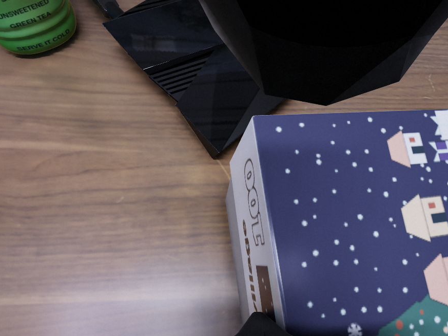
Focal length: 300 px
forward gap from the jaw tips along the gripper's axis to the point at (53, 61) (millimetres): 146
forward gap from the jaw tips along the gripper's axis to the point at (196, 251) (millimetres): 91
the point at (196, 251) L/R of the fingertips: left
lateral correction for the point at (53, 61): left
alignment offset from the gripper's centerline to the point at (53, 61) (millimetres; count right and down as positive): -158, -136
